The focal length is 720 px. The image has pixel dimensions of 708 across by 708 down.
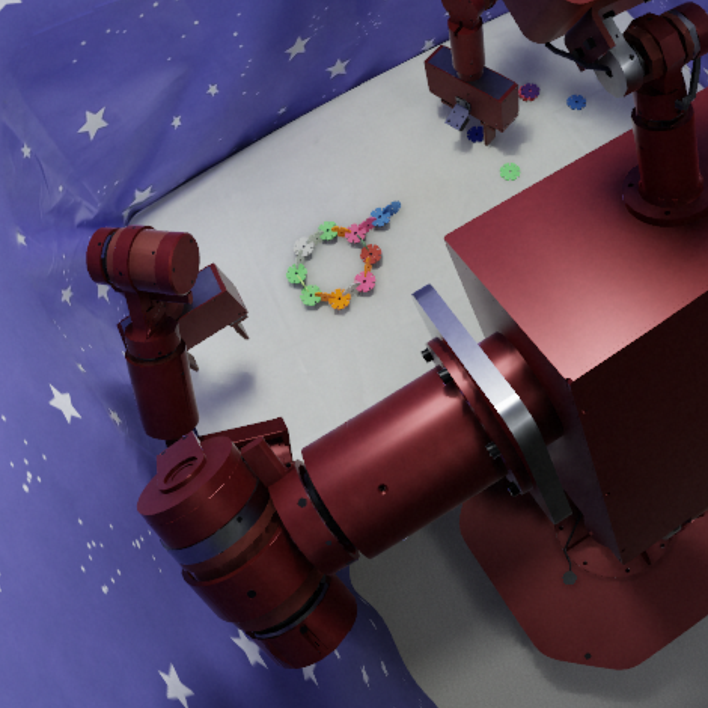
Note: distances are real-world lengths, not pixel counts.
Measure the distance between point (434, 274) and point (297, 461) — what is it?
58.9cm

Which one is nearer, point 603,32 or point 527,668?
point 603,32

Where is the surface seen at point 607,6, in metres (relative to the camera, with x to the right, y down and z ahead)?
(0.131, -0.187, 0.336)

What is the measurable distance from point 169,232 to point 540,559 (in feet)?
3.39

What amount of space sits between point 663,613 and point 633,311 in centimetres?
112.7

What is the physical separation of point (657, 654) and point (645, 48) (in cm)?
149.5

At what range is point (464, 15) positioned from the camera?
0.84 meters

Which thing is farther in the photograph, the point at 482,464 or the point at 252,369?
the point at 252,369

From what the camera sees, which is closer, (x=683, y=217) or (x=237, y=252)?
(x=683, y=217)

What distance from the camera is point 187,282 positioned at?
2.231ft

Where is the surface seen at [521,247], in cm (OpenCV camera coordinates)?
(11.0, -7.0, 46.2)

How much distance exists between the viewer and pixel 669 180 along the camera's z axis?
16.03 inches

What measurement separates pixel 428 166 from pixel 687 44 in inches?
30.69

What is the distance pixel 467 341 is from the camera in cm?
45.4

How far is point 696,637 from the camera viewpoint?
1434 mm

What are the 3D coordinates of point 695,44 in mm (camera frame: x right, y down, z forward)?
(188, -175, 346)

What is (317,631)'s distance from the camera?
0.50 m

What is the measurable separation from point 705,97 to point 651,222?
0.498 ft

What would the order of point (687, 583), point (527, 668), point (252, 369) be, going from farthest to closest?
point (527, 668)
point (687, 583)
point (252, 369)

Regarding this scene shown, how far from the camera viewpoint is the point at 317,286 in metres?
1.06

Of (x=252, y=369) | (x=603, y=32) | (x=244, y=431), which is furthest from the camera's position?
(x=252, y=369)

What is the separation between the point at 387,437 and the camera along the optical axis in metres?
0.47

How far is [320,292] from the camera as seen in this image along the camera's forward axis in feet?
3.42
